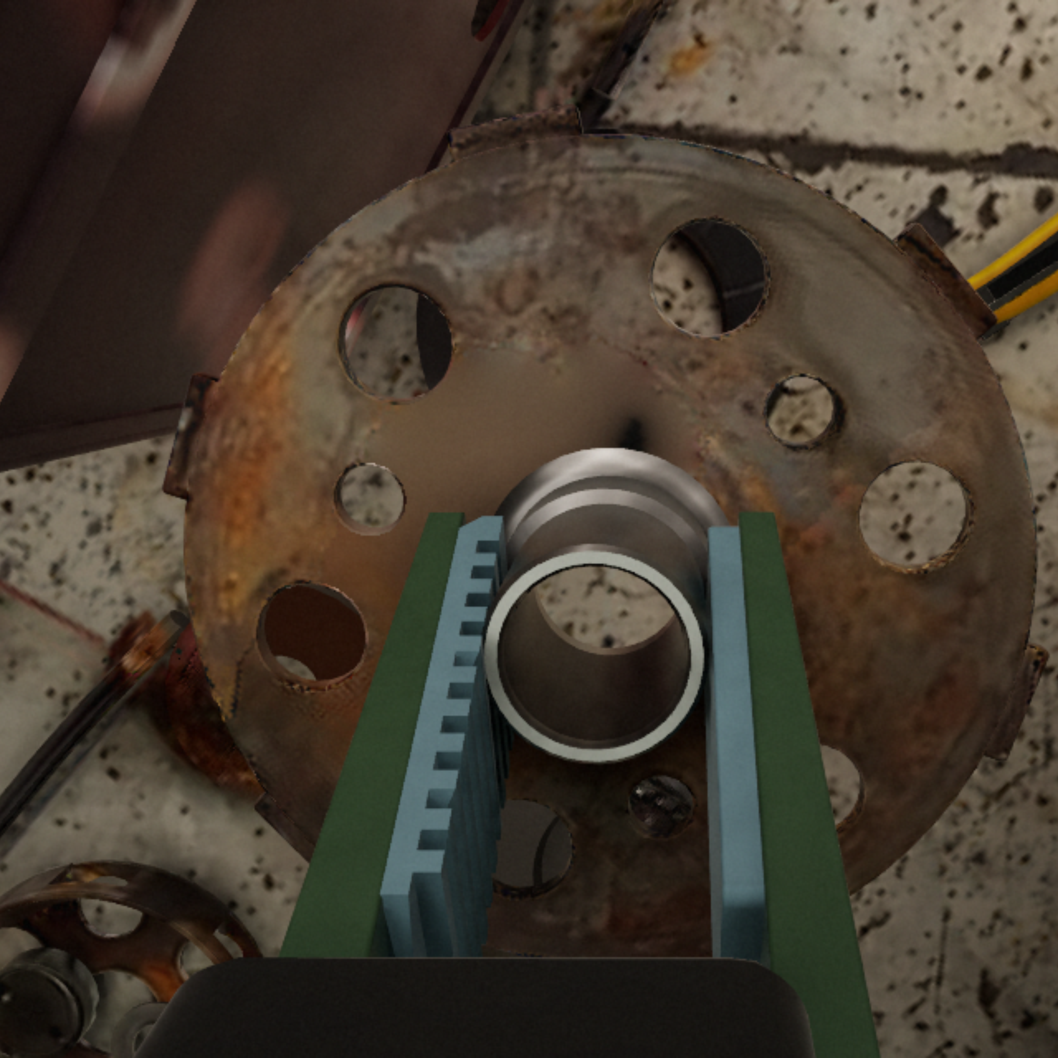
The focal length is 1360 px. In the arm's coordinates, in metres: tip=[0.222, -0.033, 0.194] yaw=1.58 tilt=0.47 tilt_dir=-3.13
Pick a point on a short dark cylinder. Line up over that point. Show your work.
Short dark cylinder: pixel (23, 1025)
Where the gripper would land: (645, 423)
Offset right in the image ≈ -0.190 m
Offset up in the image ≈ -0.183 m
Image right, in the arm's axes = (cos(yaw), sin(yaw)) = (cos(1.58), sin(1.58)) = (-0.009, 1.000)
Image up, in the arm's axes = (-sin(yaw), cos(yaw)) = (-1.000, -0.009)
Move = offset right · image right + offset up · image up = -0.190 · (-0.009, 1.000) + (-0.183) · (-1.000, -0.009) = (0.185, -0.188) m
Goal = tip + move = (0.222, -0.033) + (0.185, -0.188) = (0.407, -0.221) m
Distance to move = √(0.185² + (-0.188)²) = 0.264 m
Lined up before moving (within 0.02 m)? 0.264 ≥ 0.02, so no
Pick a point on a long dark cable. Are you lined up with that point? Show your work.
Long dark cable: pixel (123, 673)
Where the gripper would land: (645, 423)
Offset right in the image ≈ -0.155 m
Offset up in the image ≈ -0.074 m
Image right, in the arm's axes = (cos(yaw), sin(yaw)) = (cos(1.58), sin(1.58)) = (-0.009, 1.000)
Image up, in the arm's axes = (-sin(yaw), cos(yaw)) = (-1.000, -0.009)
Move = offset right · image right + offset up · image up = -0.155 · (-0.009, 1.000) + (-0.074) · (-1.000, -0.009) = (0.075, -0.154) m
Goal = tip + move = (0.222, -0.033) + (0.075, -0.154) = (0.297, -0.187) m
Distance to move = √(0.075² + (-0.154)²) = 0.171 m
Lined up (within 0.02 m)? 0.171 ≥ 0.02, so no
